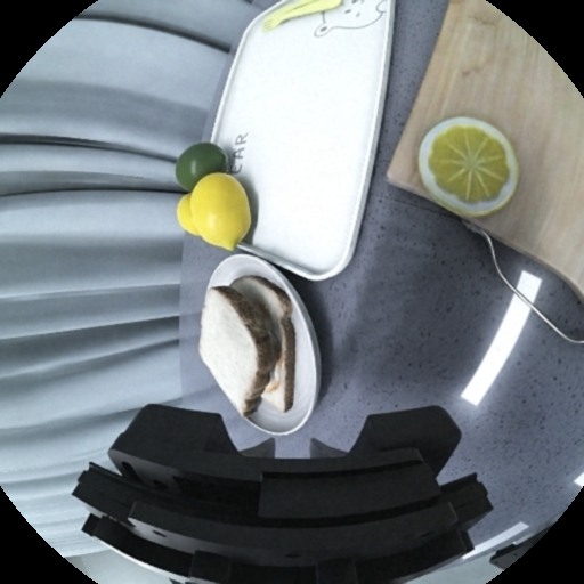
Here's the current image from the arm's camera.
Prompt: I want to know how far the yellow lemon slice at pixel (452,167) is from the camera. (in inches)
Response: 3.8 inches

Prompt: What's the z-distance of the bread slice at pixel (237,350) from the camera? (in inches)
Response: 8.3 inches

Prompt: How far away from the viewer does point (376,275) sit? (in inches)
Response: 6.4 inches

Prompt: Let me know the depth of point (244,155). (in inches)
Response: 9.9 inches

